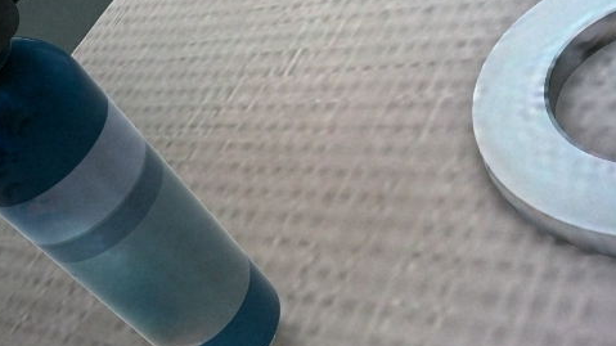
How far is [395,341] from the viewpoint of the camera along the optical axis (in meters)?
0.255

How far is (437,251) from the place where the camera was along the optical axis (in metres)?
0.270

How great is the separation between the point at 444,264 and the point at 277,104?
4.99 inches

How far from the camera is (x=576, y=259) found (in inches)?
9.63

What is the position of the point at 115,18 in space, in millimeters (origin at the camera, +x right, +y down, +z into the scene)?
(-117, -93, 484)

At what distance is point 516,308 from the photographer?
24.3 centimetres

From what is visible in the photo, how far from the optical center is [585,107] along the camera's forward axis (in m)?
0.280

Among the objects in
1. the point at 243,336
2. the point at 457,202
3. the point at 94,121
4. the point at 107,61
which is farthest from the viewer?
the point at 107,61

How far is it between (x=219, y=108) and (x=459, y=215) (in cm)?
14.6

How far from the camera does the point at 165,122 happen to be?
390 mm

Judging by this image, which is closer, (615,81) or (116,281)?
(116,281)

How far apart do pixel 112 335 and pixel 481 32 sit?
0.629 ft

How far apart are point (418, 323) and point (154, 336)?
0.085 m

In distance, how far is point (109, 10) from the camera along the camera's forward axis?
0.494m

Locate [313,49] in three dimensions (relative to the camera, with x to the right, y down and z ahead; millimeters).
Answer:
(2, -58, 374)

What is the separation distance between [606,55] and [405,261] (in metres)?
0.106

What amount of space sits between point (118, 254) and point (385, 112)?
6.17 inches

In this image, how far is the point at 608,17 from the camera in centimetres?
28.6

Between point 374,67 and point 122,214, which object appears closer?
point 122,214

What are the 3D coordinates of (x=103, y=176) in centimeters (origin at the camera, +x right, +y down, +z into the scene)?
(-4.7, 0.1, 18.5)

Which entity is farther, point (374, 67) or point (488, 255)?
point (374, 67)

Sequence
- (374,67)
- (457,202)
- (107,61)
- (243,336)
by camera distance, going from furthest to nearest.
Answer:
(107,61), (374,67), (457,202), (243,336)

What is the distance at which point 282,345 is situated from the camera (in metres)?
0.274
